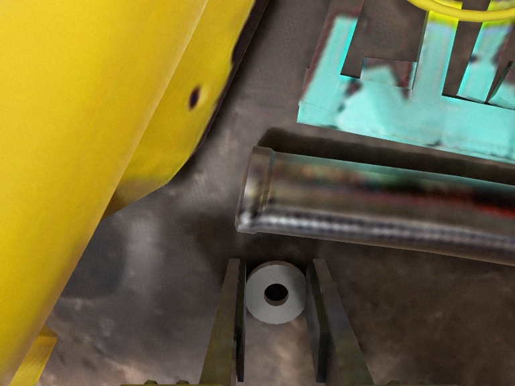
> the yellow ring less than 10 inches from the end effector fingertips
yes
